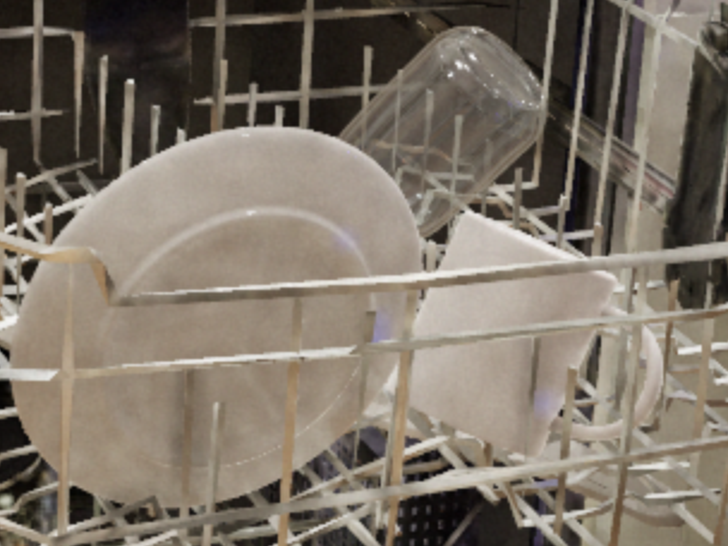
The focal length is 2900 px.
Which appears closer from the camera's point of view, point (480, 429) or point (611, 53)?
point (480, 429)

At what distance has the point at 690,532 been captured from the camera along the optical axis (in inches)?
76.12

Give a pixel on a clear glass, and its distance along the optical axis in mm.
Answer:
(463, 123), 1510 mm

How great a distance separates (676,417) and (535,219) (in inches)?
8.42

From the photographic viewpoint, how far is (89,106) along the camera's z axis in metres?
2.302

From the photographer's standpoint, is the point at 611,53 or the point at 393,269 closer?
the point at 393,269

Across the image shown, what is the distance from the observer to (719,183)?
5.221ft

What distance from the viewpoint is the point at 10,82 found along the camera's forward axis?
2.270 meters

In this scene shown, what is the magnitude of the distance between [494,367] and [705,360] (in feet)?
0.345

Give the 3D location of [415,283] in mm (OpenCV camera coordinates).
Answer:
(22, 5, 1240)

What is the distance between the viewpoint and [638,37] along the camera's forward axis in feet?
5.902

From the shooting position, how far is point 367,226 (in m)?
1.307

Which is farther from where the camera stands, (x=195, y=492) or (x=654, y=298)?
(x=654, y=298)

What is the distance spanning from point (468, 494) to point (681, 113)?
0.314 m

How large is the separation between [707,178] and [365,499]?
1.341 feet

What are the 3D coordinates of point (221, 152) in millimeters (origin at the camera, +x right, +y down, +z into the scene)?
(-62, -52, 1258)

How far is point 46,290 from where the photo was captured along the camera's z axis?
1.257 meters

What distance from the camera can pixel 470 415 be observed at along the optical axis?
1.380 m
